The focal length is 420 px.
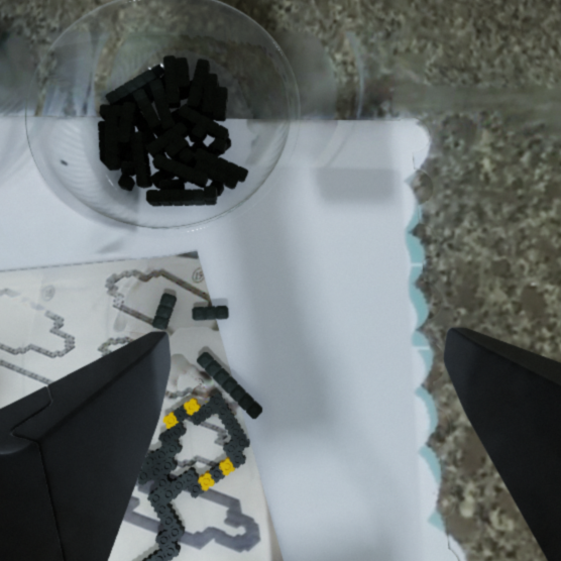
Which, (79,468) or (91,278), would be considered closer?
(79,468)

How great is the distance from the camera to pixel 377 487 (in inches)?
10.59

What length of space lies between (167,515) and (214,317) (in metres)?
0.118

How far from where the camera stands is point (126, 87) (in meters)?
0.287

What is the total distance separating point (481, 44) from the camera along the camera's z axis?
326 mm

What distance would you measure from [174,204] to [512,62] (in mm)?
288

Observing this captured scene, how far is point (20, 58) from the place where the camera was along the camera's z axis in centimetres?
30.6

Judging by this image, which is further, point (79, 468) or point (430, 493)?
point (430, 493)

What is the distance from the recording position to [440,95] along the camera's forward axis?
31.7cm

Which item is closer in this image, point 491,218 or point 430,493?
point 430,493

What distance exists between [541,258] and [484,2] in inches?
8.50

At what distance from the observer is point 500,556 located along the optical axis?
267mm

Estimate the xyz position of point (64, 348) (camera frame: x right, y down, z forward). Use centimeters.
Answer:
(-13.9, 4.3, 27.1)

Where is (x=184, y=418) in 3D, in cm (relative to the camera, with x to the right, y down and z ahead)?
(-5.9, 8.5, 26.1)

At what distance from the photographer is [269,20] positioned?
32.1 centimetres

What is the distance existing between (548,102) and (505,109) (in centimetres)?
3.7

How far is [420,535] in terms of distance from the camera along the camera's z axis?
266mm
